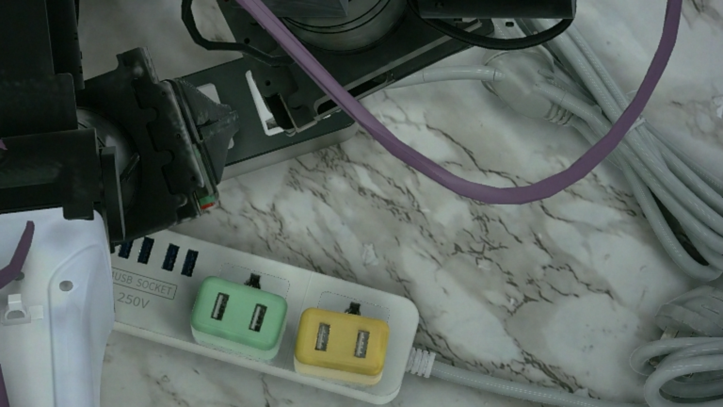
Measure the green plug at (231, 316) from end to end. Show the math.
Actual span ≈ 4.5 cm
Edges: (194, 305), (284, 333)
Apparent span = sqrt((284 - 194)^2 + (333 - 305)^2) = 94 px
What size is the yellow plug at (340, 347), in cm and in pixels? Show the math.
Actual span ≈ 4.1 cm
Edges: (296, 339), (385, 355)
Apparent span = sqrt((385 - 296)^2 + (355 - 339)^2) = 90 px
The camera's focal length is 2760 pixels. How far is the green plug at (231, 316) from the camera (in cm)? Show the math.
Distance from the camera = focal length * actual span / apparent span = 2760 * 4.5 / 94 = 132.1 cm
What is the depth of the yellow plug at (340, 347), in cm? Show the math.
Distance from the camera = focal length * actual span / apparent span = 2760 * 4.1 / 90 = 125.7 cm
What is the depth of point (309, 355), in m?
1.26
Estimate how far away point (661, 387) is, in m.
1.31
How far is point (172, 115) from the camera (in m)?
1.23
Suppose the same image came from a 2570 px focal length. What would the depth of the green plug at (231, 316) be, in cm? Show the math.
Distance from the camera = focal length * actual span / apparent span = 2570 * 4.5 / 94 = 123.0 cm
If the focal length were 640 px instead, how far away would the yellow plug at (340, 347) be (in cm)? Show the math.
Distance from the camera = focal length * actual span / apparent span = 640 * 4.1 / 90 = 29.2 cm
